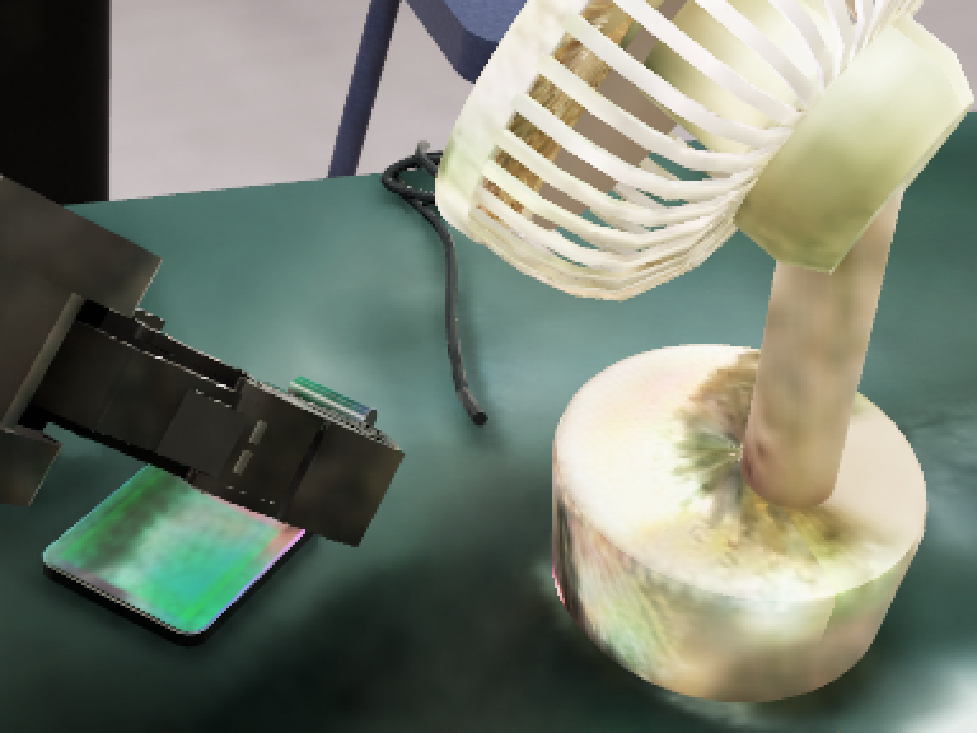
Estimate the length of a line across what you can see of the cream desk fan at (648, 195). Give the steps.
Physical span ≈ 10.6 cm
Edge pixels: (437, 171), (895, 224)
Span in pixels = sqrt((895 - 437)^2 + (224 - 171)^2) = 461 px
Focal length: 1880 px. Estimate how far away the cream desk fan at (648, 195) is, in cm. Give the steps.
Depth = focal length * physical span / span in pixels = 1880 * 10.6 / 461 = 43.2 cm
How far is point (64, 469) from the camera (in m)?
0.519
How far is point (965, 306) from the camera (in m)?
0.664
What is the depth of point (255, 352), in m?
0.576
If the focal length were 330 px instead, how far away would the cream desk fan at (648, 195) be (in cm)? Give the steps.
Depth = focal length * physical span / span in pixels = 330 * 10.6 / 461 = 7.6 cm
